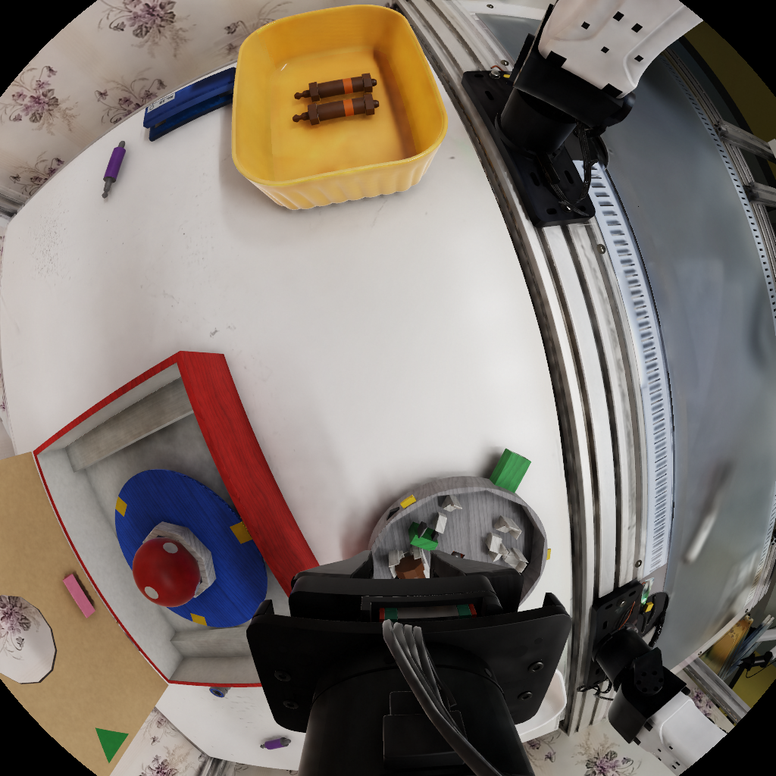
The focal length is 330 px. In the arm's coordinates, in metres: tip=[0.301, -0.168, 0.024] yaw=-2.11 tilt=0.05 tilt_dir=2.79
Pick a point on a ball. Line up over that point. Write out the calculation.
Ball: at (173, 572)
Where the gripper would land: (396, 509)
Offset right in the image ≈ -0.178 m
Offset up in the image ≈ -0.046 m
Image right, in the arm's axes = (cos(yaw), sin(yaw)) = (cos(-2.11), sin(-2.11)) = (-0.513, -0.858)
Image up, in the arm's axes = (-sin(yaw), cos(yaw)) = (0.858, -0.513)
Move = offset right · image right + offset up · image up = -0.178 · (-0.513, -0.858) + (-0.046) · (0.858, -0.513) = (0.052, 0.176) m
Goal = tip + move = (0.301, -0.168) + (0.052, 0.176) = (0.353, 0.008) m
Length of the move = √(0.052² + 0.176²) = 0.184 m
Lined up already (within 0.02 m)? 0.184 ≥ 0.02, so no
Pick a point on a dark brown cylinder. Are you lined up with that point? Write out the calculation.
Dark brown cylinder: at (361, 104)
Where the gripper would land: (396, 509)
Offset right in the image ≈ -0.030 m
Offset up in the image ≈ 0.357 m
Image right, in the arm's axes = (cos(yaw), sin(yaw)) = (cos(-2.11), sin(-2.11)) = (-0.513, -0.858)
Image up, in the arm's axes = (-sin(yaw), cos(yaw)) = (0.858, -0.513)
Move = offset right · image right + offset up · image up = -0.030 · (-0.513, -0.858) + 0.357 · (0.858, -0.513) = (0.322, -0.157) m
Goal = tip + move = (0.301, -0.168) + (0.322, -0.157) = (0.623, -0.325) m
Length of the move = √(0.322² + (-0.157)²) = 0.358 m
Lined up (within 0.02 m)? 0.358 ≥ 0.02, so no
